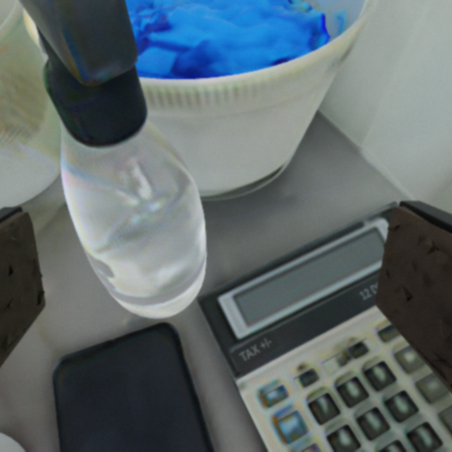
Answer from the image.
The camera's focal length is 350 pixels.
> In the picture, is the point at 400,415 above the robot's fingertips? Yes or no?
No.
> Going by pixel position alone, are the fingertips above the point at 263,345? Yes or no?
Yes.
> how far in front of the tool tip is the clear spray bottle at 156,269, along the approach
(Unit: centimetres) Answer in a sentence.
For the fingertips to be even with the clear spray bottle at 156,269, the arm must advance 8 cm.
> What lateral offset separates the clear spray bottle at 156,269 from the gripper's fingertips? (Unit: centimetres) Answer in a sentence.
The off-center distance of the clear spray bottle at 156,269 from the gripper centerline is 2 cm to the left.
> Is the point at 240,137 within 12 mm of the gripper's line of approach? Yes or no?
No
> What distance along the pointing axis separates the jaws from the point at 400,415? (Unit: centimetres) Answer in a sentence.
To be level with the point at 400,415, the gripper must still advance 7 cm.
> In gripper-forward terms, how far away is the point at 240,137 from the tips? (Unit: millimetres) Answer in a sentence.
Along where the gripper points, the separation between its tips and the point at 240,137 is 135 mm.
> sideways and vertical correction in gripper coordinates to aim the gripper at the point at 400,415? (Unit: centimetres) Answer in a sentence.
To line the gripper up with the point at 400,415 in its own frame, it should move 11 cm to the right and 12 cm down.
